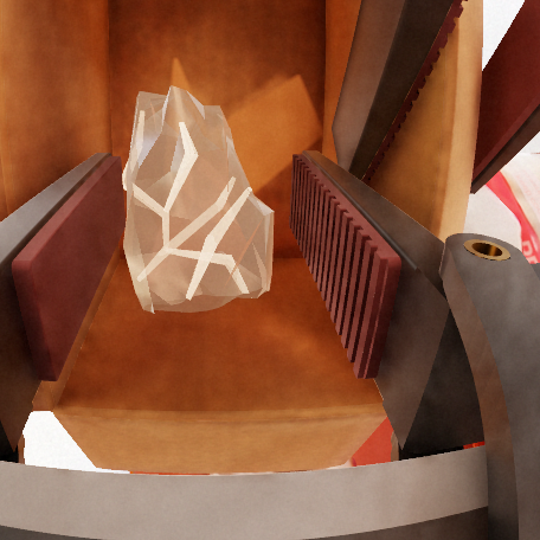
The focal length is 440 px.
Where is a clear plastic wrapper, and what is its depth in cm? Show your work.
Location: (181, 166)
Opposite edges: (126, 200), (257, 197)
Size in pixels = √((257 - 126)² + (200 - 197)²) = 131 px
Real size ≈ 4.7 cm
Distance from the camera = focal length × real size / size in pixels = 440 × 4.7 / 131 = 15.8 cm
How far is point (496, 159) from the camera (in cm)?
10.4
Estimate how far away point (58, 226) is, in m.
0.069
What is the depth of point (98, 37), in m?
0.141
